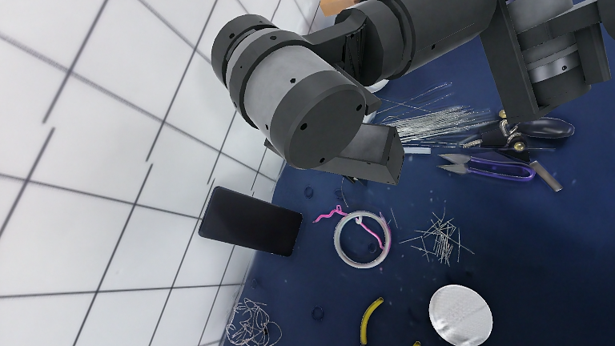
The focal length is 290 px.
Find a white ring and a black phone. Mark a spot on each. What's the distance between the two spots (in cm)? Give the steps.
White ring: pixel (363, 212), depth ≈ 47.1 cm
Black phone: pixel (257, 218), depth ≈ 47.4 cm
Offset across the image ≈ 17.0 cm
Depth offset = 47.4 - 47.1 = 0.3 cm
Total distance = sqrt(offset across the image^2 + depth offset^2) = sqrt(17.0^2 + 0.3^2) = 17.0 cm
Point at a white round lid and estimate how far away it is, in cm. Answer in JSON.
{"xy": [451, 310], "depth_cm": 37.1}
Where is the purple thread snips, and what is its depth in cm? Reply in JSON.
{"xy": [504, 166], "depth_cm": 41.9}
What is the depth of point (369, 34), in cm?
20.0
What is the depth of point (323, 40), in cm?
18.8
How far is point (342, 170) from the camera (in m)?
0.375
